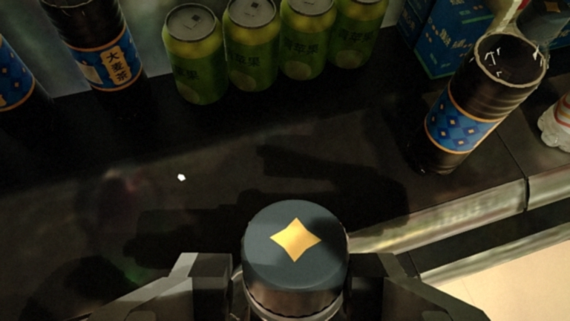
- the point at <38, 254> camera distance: 42.4 cm
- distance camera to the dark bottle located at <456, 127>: 39.2 cm
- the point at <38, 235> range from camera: 43.3 cm
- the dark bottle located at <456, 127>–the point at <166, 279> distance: 35.5 cm
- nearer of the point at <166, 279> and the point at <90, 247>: The point at <166, 279>
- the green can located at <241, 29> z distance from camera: 43.6 cm
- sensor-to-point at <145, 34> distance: 47.2 cm
